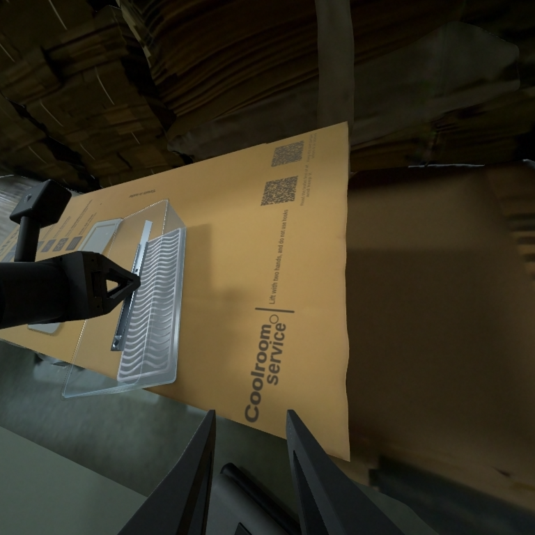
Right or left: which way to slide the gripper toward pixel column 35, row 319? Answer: From what I can see, left.
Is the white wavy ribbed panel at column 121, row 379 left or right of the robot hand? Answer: Looks like left.
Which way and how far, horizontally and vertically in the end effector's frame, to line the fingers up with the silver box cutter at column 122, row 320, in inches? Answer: The alignment correction needed for the silver box cutter at column 122, row 320 in gripper coordinates is 6.5 inches to the left and 1.7 inches down.
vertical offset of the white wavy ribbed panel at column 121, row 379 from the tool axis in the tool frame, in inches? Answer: The up/down offset of the white wavy ribbed panel at column 121, row 379 from the tool axis, in the gripper frame, is 4.5 inches down.
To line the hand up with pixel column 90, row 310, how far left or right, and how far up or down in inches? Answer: Approximately 5.7 inches to the left and 0.4 inches up.
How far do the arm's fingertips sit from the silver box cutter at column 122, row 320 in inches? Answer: The fingertips are 9.8 inches from the silver box cutter at column 122, row 320.
